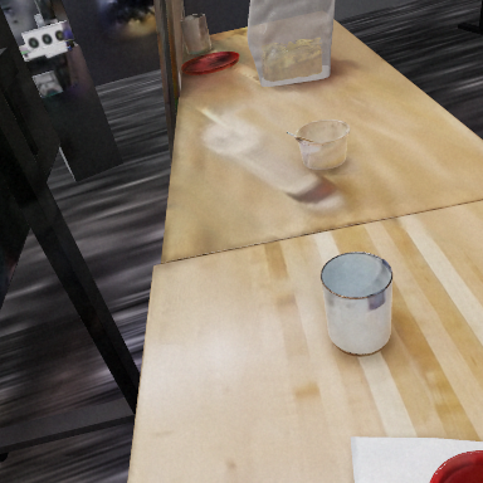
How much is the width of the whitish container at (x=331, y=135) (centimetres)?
Approximately 9 cm
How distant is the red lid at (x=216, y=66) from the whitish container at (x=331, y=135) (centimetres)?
Approximately 79 cm
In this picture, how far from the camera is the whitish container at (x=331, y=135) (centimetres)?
Approximately 90 cm
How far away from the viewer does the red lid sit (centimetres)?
Approximately 154 cm
